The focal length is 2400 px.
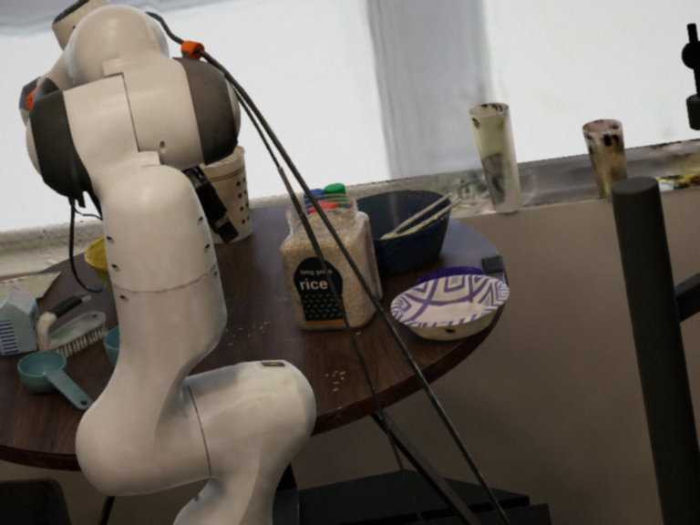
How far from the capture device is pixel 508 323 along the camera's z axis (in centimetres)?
395.6

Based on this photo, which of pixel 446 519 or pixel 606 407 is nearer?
pixel 446 519

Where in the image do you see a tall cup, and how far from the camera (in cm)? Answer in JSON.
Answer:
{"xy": [504, 198], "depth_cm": 385.5}

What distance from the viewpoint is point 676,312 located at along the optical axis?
2176 mm

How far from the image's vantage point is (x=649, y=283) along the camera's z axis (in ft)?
7.063

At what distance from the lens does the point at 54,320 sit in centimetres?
308.9

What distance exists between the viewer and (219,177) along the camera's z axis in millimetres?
3342

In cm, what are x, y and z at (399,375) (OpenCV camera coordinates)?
(6.0, 13.6, 287.3)

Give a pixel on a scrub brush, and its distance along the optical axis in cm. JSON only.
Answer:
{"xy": [92, 325], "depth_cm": 313.0}

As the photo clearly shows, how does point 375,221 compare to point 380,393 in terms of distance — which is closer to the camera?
point 380,393

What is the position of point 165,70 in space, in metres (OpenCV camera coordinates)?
(-0.188, -0.196, 2.446)

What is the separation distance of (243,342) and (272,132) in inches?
25.68

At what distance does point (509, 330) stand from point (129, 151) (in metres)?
1.638

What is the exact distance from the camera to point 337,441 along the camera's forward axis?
4080mm

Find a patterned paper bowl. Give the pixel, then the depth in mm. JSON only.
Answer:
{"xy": [473, 301], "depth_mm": 3015}

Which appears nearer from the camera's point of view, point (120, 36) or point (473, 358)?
point (120, 36)

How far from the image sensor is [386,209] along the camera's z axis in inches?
128.90

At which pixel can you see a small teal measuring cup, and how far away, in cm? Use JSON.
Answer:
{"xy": [32, 368], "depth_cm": 304.4}

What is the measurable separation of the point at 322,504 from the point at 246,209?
1.531 ft

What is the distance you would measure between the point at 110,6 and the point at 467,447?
1711 millimetres

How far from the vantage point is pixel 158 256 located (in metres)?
2.382
